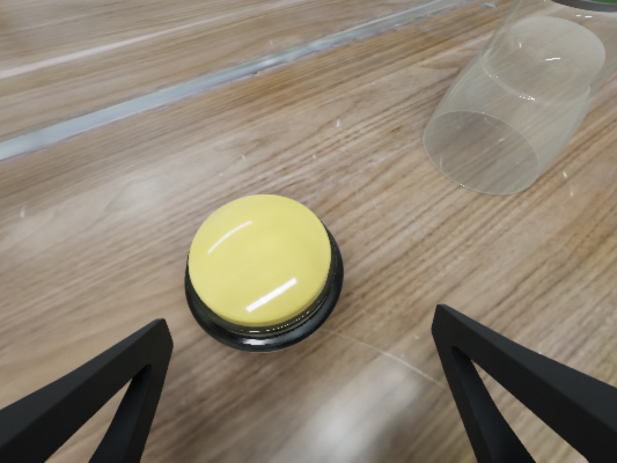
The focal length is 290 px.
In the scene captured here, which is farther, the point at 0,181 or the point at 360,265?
the point at 0,181

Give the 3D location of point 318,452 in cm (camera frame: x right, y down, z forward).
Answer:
(0.5, 10.0, 13.2)

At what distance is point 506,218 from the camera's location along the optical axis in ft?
0.65

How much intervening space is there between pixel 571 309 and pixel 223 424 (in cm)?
20.2

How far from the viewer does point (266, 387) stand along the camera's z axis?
0.14m

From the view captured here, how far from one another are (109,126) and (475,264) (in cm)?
28.5

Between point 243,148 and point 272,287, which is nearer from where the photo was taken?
point 272,287

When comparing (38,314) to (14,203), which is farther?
(14,203)

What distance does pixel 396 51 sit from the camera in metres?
0.30

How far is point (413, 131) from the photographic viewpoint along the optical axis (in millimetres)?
237

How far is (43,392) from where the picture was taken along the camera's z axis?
65 mm

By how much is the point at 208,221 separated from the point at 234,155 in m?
0.09

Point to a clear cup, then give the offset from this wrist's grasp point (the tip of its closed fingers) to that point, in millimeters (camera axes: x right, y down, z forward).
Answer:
(483, 127), offset (111, -99, 67)

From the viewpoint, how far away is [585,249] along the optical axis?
18.5 cm

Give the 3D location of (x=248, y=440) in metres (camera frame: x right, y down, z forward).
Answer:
(-0.027, 0.096, 0.134)

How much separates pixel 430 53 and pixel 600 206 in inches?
8.24

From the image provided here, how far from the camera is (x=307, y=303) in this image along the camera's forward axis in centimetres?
13.5

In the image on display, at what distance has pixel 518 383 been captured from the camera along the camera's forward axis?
0.07 meters
